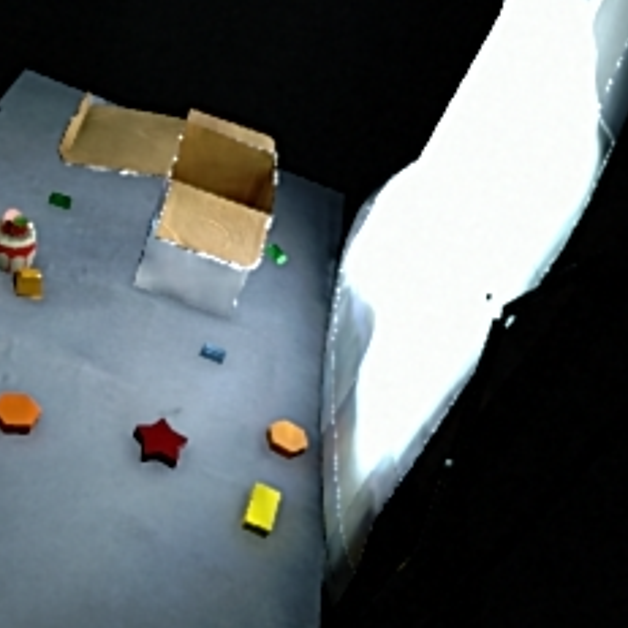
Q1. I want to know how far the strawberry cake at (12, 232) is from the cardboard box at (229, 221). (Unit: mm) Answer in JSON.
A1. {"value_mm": 281}

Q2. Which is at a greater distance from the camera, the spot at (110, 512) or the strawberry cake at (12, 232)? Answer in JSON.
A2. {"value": "strawberry cake at (12, 232)"}

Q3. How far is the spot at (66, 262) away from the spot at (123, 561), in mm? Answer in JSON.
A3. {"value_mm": 483}

